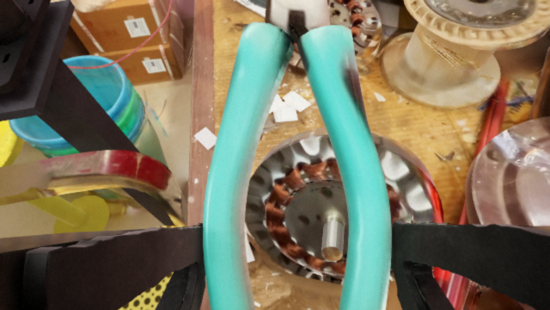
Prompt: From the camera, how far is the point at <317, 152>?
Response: 18.4 centimeters

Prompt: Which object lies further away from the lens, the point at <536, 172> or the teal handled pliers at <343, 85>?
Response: the point at <536, 172>

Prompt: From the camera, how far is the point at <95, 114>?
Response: 50.9 centimeters

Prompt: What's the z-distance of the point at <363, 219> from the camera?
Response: 8.8 centimeters

